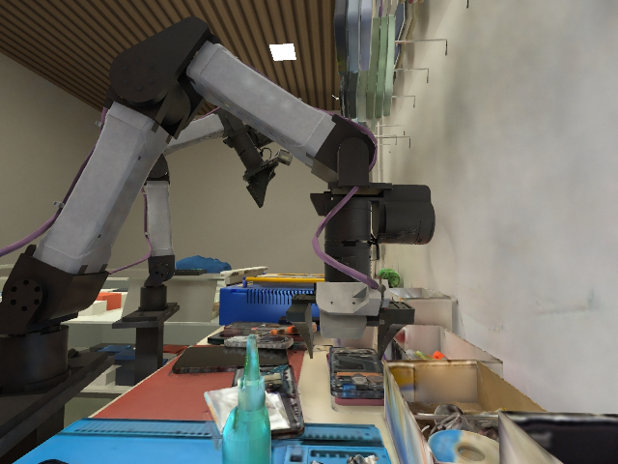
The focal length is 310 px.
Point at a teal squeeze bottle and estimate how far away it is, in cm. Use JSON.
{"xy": [251, 429], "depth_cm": 21.9}
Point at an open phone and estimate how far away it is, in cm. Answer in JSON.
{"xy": [346, 372], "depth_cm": 40.0}
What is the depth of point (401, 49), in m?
0.771
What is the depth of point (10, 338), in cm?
33.2
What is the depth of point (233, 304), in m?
0.679
